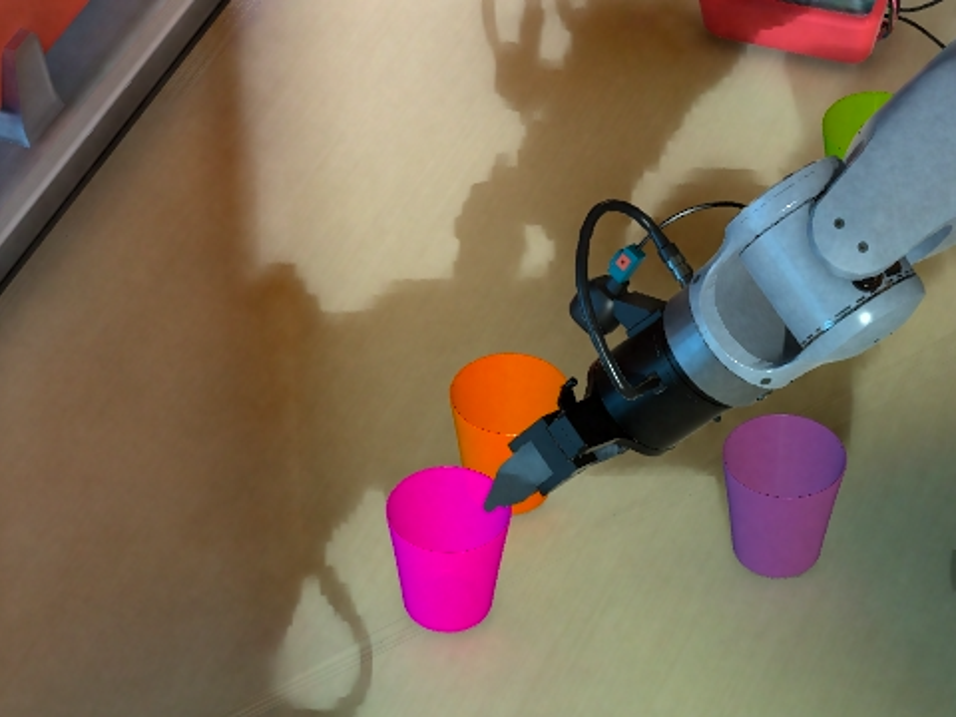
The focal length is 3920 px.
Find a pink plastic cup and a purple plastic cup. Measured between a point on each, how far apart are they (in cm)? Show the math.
Pink plastic cup: at (461, 536), depth ≈ 243.9 cm
Purple plastic cup: at (773, 463), depth ≈ 246.2 cm
Gap across the image ≈ 20.2 cm
Depth gap = 246.2 − 243.9 = 2.3 cm
Straight-line distance = √(gap across the image² + depth gap²) = √(20.2² + 2.3²) = 20.3 cm
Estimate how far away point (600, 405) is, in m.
2.241
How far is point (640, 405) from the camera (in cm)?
223.1
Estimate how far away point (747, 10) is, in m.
2.822
